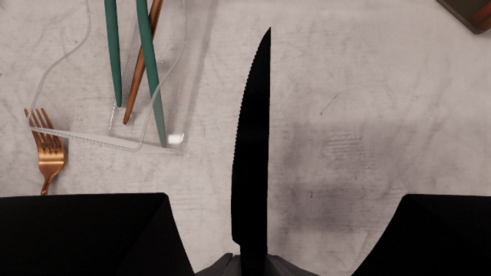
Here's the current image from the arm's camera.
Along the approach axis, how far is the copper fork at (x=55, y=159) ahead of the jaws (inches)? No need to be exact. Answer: Ignoring sideways offset, the copper fork at (x=55, y=159) is ahead of the fingertips along the gripper's axis by 4in.
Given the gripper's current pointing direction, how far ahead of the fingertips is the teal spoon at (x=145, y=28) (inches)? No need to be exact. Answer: The forward offset of the teal spoon at (x=145, y=28) from the gripper's fingertips along the gripper's pointing direction is 3in.
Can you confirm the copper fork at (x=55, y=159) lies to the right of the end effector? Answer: Nope
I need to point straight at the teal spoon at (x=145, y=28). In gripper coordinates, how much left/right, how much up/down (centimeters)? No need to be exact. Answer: To line the gripper up with the teal spoon at (x=145, y=28) in its own frame, it should move 8cm to the left and 12cm up.
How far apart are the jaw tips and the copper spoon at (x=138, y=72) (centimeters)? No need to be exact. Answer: The copper spoon at (x=138, y=72) sits 16cm from the gripper's fingertips.
